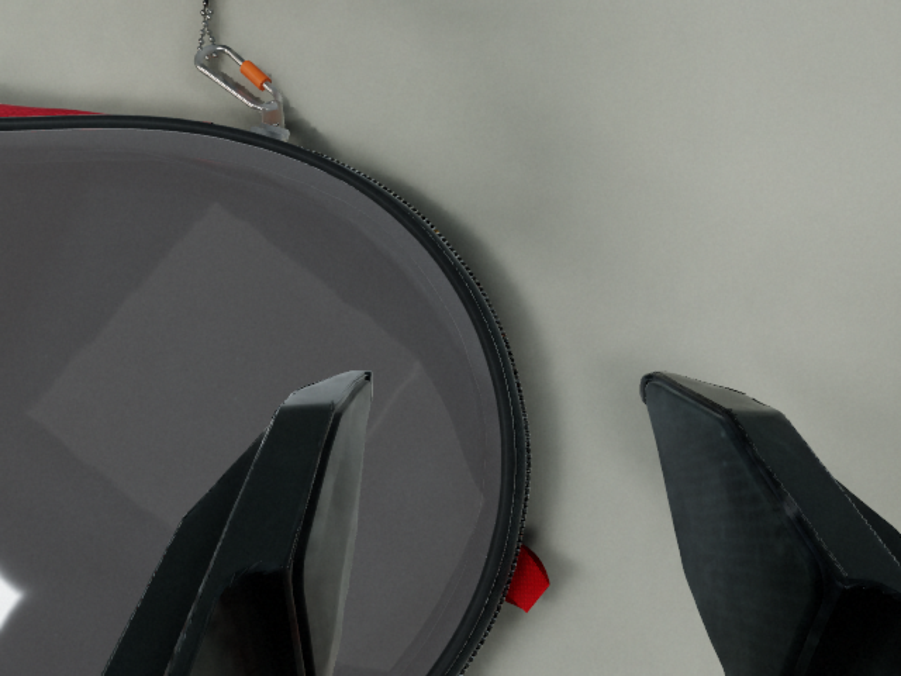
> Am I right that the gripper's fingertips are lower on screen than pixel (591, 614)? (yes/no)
No.
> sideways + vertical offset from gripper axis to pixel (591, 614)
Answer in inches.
1.1 inches right, then 3.5 inches down.
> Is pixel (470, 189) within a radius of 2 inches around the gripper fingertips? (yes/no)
No.
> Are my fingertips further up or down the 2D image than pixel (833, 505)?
Up.
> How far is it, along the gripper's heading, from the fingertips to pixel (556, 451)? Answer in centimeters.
5.4 centimeters.
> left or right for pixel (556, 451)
Right.
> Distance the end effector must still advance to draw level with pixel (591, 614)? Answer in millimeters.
27 millimeters.
